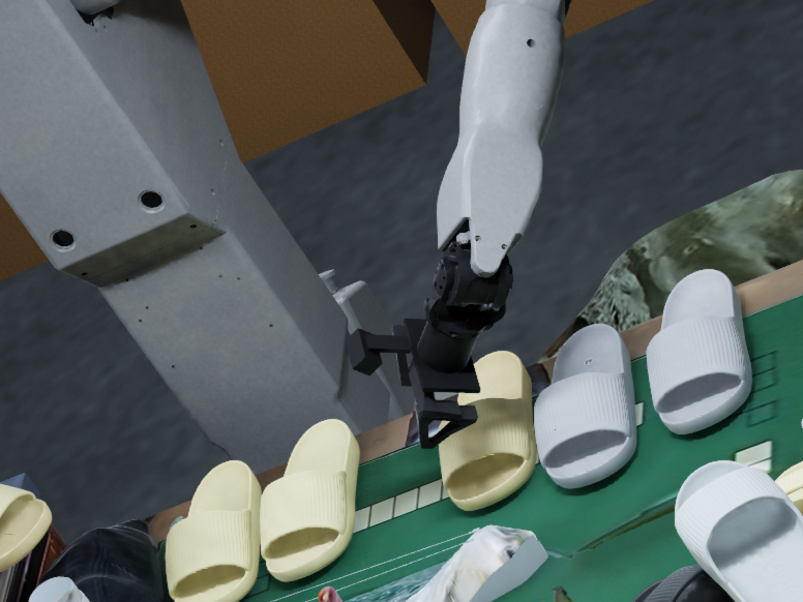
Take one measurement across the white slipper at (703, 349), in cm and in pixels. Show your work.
True size: about 10.9 cm
Opposite edges: (646, 359), (745, 343)
Apparent size = sqrt((745 - 646)^2 + (359 - 343)^2) = 100 px
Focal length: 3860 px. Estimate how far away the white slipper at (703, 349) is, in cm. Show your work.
Distance from the camera = focal length * true size / apparent size = 3860 * 10.9 / 100 = 420.7 cm
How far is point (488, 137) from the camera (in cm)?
410.2
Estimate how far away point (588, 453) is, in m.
4.210
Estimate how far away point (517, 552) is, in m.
4.105
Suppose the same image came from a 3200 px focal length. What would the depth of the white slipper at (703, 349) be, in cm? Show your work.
Distance from the camera = focal length * true size / apparent size = 3200 * 10.9 / 100 = 348.8 cm
